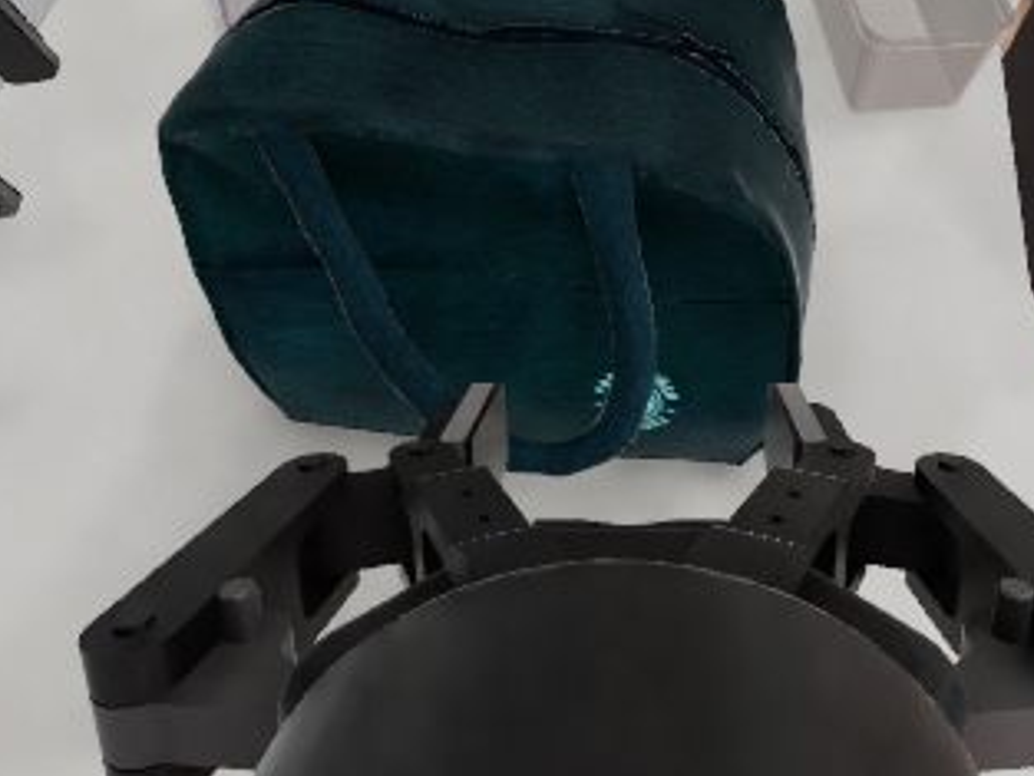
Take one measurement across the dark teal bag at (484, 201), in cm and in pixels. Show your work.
True size ≈ 22.3 cm
Edge pixels: (171, 201), (815, 201)
Size in the image = 815 - 171 = 644 px
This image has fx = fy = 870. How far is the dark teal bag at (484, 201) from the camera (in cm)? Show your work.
Distance = focal length × true size / size in the image = 870 × 22.3 / 644 = 30.1 cm
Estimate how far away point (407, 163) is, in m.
0.264
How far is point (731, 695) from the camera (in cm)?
6.2
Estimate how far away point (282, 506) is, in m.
0.141
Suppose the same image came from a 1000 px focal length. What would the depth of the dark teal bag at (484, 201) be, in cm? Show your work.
Distance = focal length × true size / size in the image = 1000 × 22.3 / 644 = 34.6 cm
